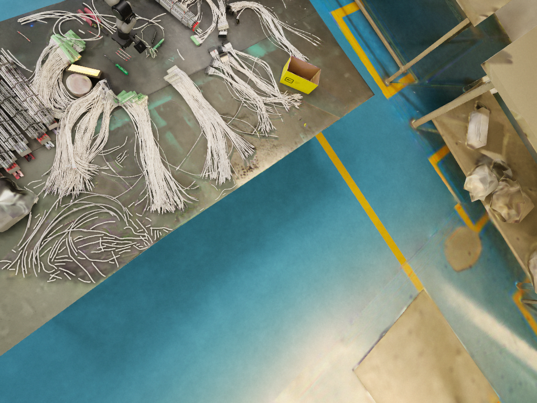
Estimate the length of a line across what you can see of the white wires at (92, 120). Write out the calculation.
True size ≈ 53.7 cm
Edges: (71, 191), (105, 79)
Apparent size = √((105 - 71)² + (191 - 79)²) = 117 px
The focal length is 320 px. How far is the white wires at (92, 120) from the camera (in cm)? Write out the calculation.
Distance from the camera = focal length × true size / apparent size = 320 × 53.7 / 117 = 146.9 cm
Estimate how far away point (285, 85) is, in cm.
192.2
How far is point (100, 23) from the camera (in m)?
1.59
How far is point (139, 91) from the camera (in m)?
1.61
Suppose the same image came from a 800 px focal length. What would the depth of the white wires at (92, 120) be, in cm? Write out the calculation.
Distance from the camera = focal length × true size / apparent size = 800 × 53.7 / 117 = 367.2 cm
